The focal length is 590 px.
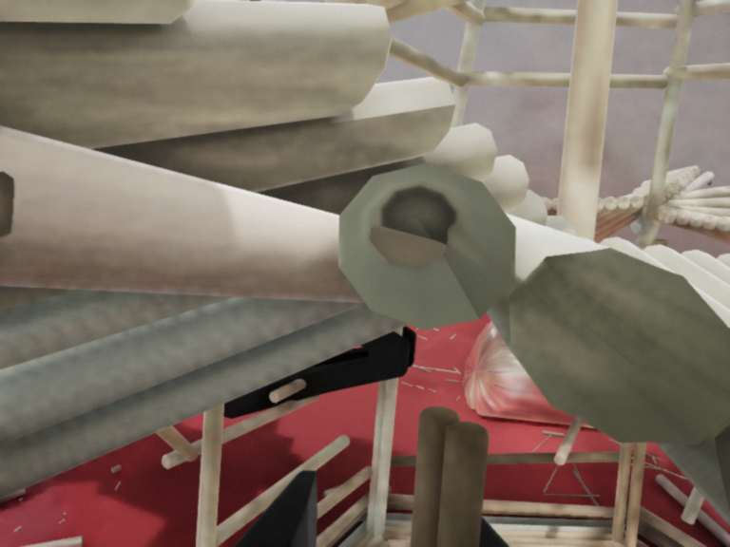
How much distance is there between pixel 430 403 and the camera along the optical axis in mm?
363

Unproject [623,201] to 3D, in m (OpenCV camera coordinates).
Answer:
(0.093, -0.026, 0.213)

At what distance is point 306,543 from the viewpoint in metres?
0.09

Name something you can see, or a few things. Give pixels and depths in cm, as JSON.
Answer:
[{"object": "wooden stick pagoda model", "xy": [268, 221], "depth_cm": 2.4}]

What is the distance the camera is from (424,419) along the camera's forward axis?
0.06 metres

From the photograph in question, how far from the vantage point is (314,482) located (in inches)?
4.05

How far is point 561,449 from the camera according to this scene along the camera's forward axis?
246 millimetres

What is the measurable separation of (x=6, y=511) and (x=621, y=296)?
338 millimetres

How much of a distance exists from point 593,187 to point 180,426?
0.31 m

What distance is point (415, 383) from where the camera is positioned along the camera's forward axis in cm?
38.2

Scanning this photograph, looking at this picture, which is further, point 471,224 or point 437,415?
point 437,415

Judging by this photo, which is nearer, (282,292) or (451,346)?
(282,292)

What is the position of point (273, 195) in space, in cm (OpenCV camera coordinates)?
(-0.6, -0.5, 3.8)

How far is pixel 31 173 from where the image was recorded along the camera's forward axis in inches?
0.63

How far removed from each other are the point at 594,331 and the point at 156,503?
1.012 feet

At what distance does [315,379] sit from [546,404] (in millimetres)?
170

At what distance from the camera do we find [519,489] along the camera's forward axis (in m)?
0.30

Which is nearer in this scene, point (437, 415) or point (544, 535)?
point (437, 415)
